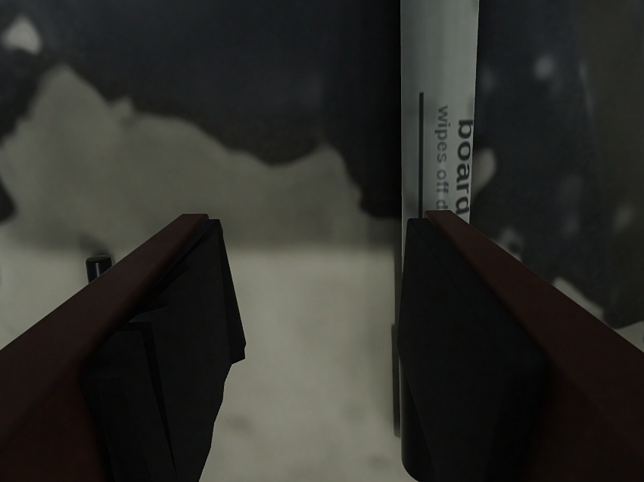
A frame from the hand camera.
In this image, which is closer: the spot at (377, 377) or the spot at (427, 393)? the spot at (427, 393)
Range to the spot at (589, 39) (inches)? A rough figure will do. 4 in
How far into the scene is the spot at (0, 218), counting from the camera (inches)? A rough figure will do. 4 in
I need to know: is the spot at (430, 436) over 0.99 in from the camera? yes
dist the spot at (0, 218) to the spot at (427, 393) (inches)? A rough figure will do. 5 in
how far the spot at (514, 308) from the spot at (589, 39)
Answer in inches. A rough figure will do. 4 in
If you stretched a string from the spot at (577, 319) straight to the spot at (377, 377), how long would it be (inches)? A rough figure will do. 4 in
